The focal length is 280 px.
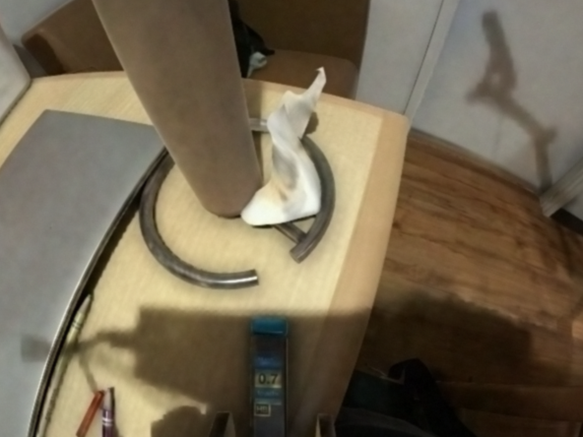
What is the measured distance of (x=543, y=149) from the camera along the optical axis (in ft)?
2.932

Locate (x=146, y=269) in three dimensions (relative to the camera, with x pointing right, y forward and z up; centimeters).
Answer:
(-9.4, 16.4, -3.2)

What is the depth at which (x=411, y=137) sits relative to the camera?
122.9 cm

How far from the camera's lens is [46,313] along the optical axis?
127mm

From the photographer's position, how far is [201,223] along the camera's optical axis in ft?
0.587

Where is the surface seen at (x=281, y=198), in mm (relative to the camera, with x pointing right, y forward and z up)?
(-6, 163, 12)

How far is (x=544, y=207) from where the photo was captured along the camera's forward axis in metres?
1.063

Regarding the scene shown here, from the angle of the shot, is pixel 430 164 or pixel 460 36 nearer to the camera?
pixel 460 36

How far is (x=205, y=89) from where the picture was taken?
0.291ft

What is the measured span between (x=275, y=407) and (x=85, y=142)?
249mm

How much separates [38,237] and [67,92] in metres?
0.262

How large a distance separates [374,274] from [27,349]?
239mm

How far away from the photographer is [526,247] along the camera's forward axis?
0.979 metres

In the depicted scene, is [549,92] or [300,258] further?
[549,92]

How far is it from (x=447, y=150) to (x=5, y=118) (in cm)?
154.0

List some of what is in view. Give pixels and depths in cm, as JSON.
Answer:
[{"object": "tall brown cylinder", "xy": [215, 136], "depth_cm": 11.0}, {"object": "curved metal holder", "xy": [173, 263], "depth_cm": 15.5}, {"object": "laptop", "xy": [55, 211], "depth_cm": 16.3}, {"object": "small reddish-brown stick", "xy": [98, 397], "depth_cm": 11.8}]

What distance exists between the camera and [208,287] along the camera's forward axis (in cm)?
15.3

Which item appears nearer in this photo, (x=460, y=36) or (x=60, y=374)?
(x=60, y=374)
